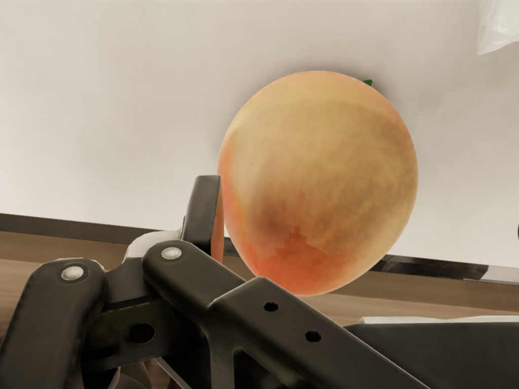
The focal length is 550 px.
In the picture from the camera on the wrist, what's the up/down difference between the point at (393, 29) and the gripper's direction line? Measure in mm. up 37
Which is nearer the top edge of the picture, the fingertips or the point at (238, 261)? the fingertips
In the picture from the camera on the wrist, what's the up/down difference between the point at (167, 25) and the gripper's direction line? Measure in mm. up 38
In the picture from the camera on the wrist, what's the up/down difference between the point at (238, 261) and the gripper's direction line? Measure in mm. down 200
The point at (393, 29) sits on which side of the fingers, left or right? right
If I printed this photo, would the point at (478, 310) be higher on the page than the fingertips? no
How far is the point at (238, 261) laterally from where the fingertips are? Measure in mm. left 49
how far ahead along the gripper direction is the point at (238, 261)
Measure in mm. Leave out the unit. 253
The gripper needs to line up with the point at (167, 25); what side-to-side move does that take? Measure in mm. left 64
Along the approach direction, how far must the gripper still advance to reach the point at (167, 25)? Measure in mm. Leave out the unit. 49
